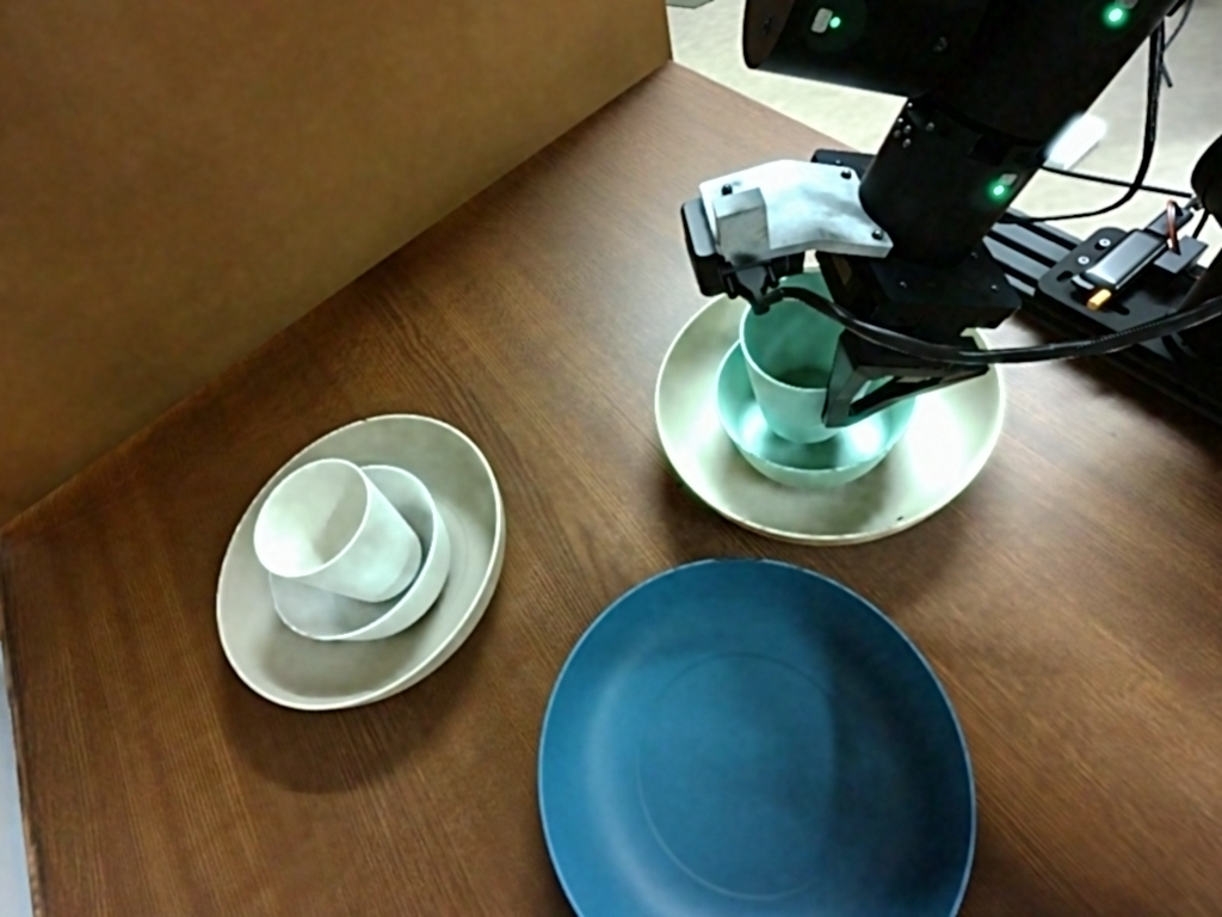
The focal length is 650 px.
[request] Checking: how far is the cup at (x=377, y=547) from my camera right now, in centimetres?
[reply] 39
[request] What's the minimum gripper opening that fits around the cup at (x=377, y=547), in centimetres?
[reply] 10
